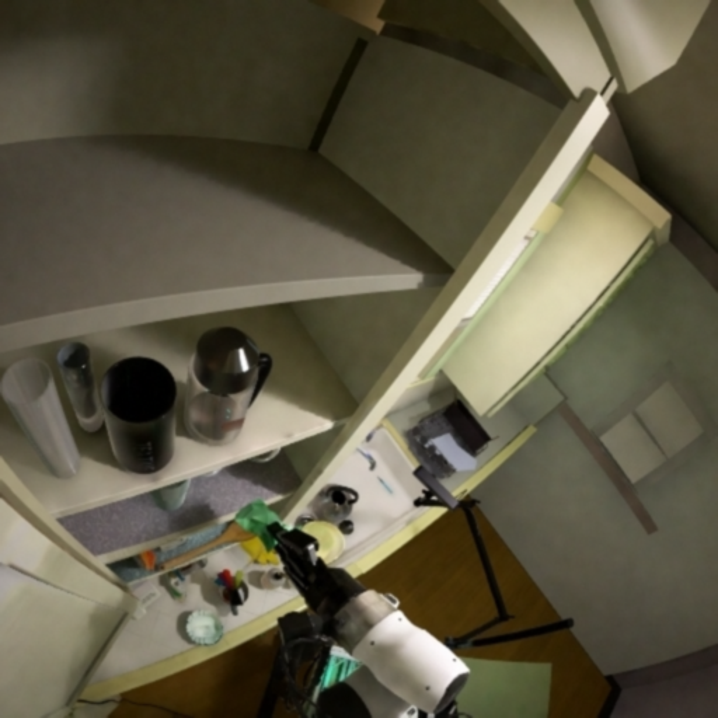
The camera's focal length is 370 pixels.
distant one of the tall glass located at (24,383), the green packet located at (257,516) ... the green packet
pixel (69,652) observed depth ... 31.3 cm
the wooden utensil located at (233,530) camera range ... 85.1 cm
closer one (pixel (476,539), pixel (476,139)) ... pixel (476,139)
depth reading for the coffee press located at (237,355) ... 32.4 cm
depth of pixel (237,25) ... 28.0 cm
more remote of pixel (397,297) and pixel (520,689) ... pixel (520,689)
